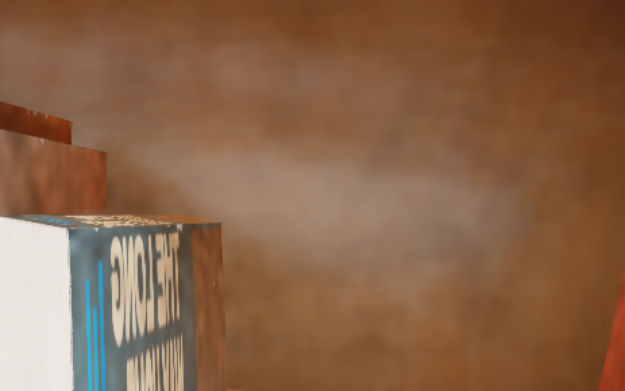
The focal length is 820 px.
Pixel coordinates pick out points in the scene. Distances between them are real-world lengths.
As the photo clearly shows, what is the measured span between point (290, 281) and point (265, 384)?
0.068 m

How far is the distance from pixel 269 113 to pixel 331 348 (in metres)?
0.156

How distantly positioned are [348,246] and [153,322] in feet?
0.800

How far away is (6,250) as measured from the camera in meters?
0.232

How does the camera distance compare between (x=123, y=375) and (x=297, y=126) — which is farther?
(x=297, y=126)

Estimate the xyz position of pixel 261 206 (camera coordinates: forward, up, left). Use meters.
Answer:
(0.529, -0.007, 0.033)

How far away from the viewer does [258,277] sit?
1.734 ft

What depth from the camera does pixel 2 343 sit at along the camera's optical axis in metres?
0.231

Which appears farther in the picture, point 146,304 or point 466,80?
point 466,80

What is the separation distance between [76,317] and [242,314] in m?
0.301

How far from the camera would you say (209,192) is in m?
0.531

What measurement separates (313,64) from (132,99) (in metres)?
0.122

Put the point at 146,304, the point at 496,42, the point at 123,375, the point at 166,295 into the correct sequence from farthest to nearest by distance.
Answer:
the point at 496,42 → the point at 166,295 → the point at 146,304 → the point at 123,375

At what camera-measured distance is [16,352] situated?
231 millimetres

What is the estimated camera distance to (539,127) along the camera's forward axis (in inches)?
20.48

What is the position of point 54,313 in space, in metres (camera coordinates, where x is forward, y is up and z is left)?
(0.229, -0.033, 0.073)

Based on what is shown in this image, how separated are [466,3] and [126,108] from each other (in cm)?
23.2

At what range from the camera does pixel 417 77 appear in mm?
525

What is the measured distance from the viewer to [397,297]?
524 millimetres

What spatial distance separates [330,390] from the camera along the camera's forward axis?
0.525m

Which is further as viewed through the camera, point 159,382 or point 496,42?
point 496,42

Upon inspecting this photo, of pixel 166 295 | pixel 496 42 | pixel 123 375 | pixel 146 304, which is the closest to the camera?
pixel 123 375

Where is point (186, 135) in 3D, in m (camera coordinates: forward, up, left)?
(0.532, 0.039, 0.082)
